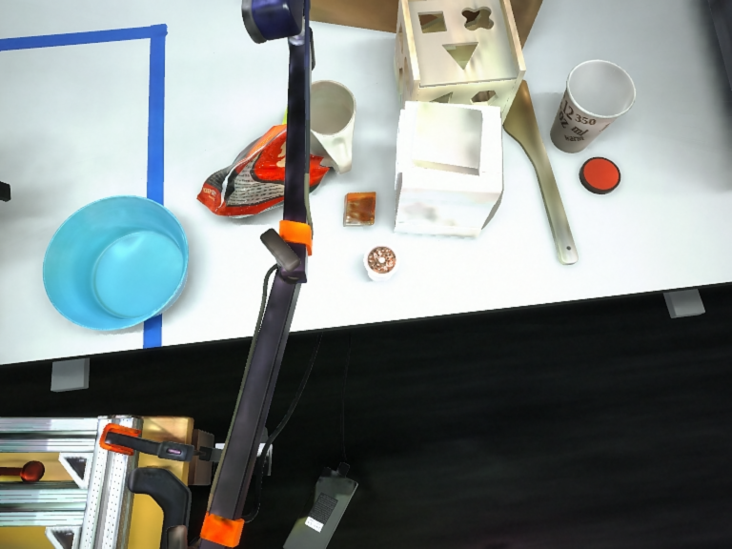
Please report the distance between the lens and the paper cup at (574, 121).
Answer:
approx. 710mm
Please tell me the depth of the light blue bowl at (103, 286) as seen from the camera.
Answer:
approx. 707mm
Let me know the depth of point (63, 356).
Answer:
approx. 680mm
